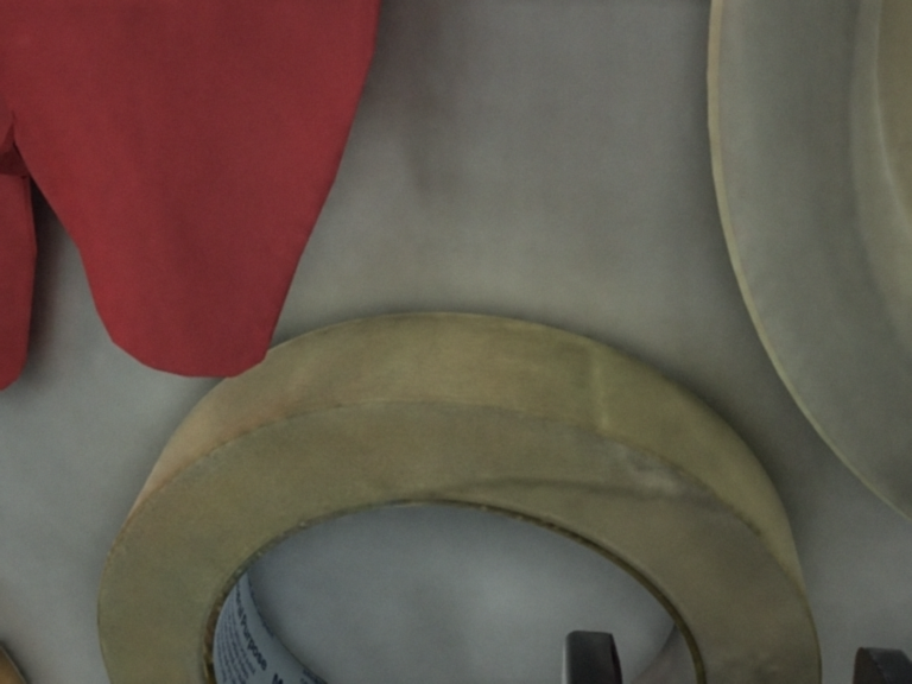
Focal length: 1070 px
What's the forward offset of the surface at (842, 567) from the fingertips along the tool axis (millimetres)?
22 millimetres.

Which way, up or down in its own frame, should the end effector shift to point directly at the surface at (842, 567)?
Up.

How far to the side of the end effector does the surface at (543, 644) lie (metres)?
Left by 0.027 metres.

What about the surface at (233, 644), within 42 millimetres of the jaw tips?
No.

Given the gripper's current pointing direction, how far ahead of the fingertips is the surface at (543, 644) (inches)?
1.3 inches.

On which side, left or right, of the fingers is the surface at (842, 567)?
Right.

